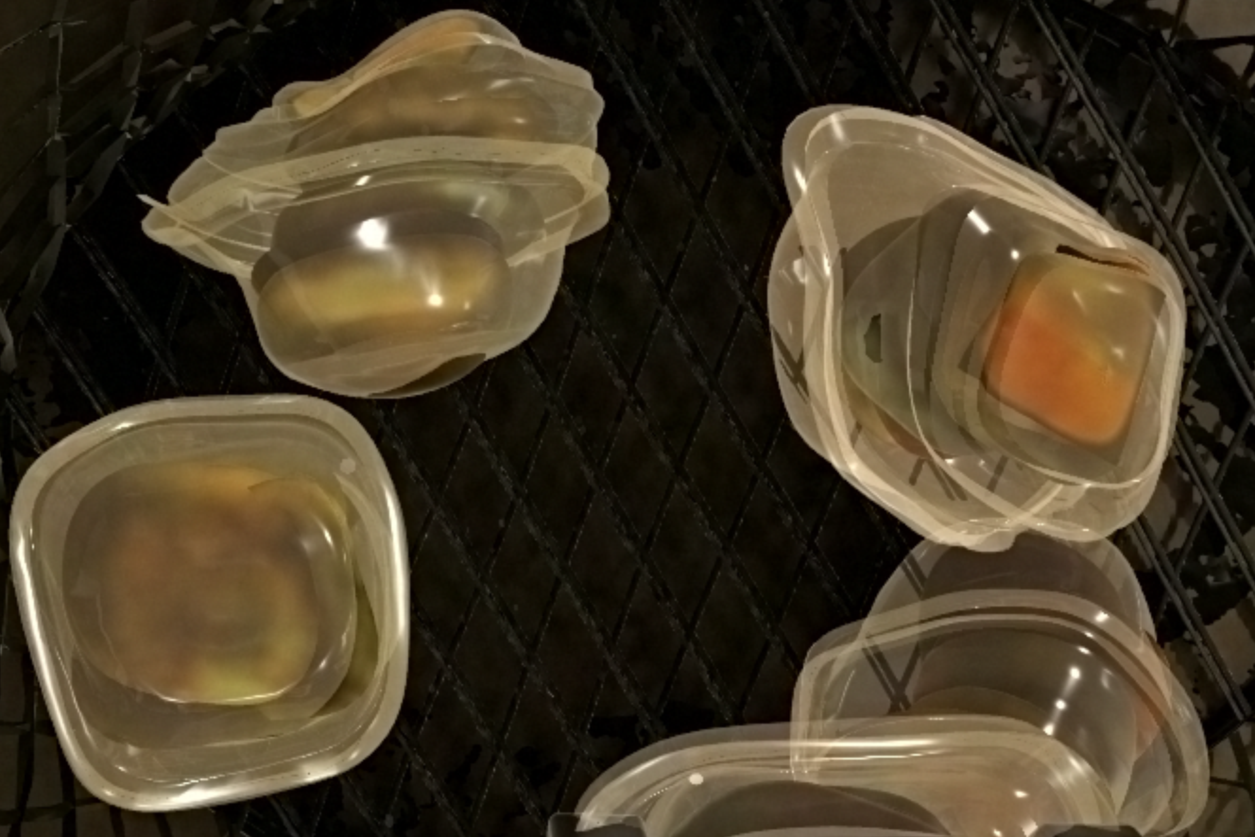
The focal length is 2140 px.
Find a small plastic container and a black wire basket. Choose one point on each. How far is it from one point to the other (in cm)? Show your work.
Small plastic container: at (382, 290), depth ≈ 20.1 cm
Black wire basket: at (101, 271), depth ≈ 24.0 cm
Offset across the image ≈ 3.1 cm
Depth offset = 24.0 - 20.1 = 3.9 cm
Straight-line distance = sqrt(offset across the image^2 + depth offset^2) = sqrt(3.1^2 + 3.9^2) = 5.0 cm
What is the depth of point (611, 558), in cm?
25.1
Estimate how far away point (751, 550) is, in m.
0.250
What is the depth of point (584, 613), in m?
0.247
